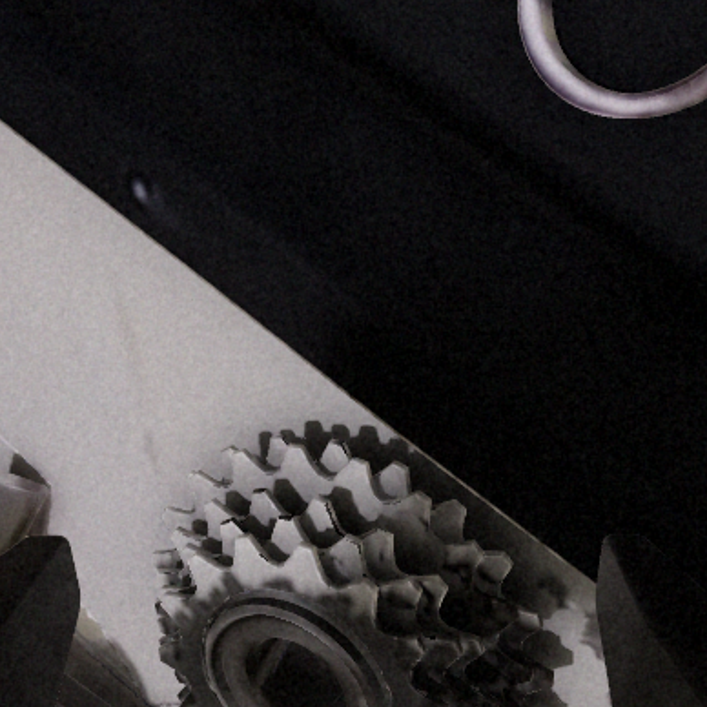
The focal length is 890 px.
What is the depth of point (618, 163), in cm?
13.6
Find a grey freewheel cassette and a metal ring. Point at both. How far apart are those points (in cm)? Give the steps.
Grey freewheel cassette: at (358, 635), depth ≈ 16.1 cm
Metal ring: at (534, 17), depth ≈ 12.9 cm
Offset across the image ≈ 10.4 cm
Depth offset = 16.1 - 12.9 = 3.2 cm
Total distance = √(offset across the image² + depth offset²) = √(10.4² + 3.2²) = 10.9 cm
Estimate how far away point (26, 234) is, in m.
0.206
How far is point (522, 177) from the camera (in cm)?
14.6
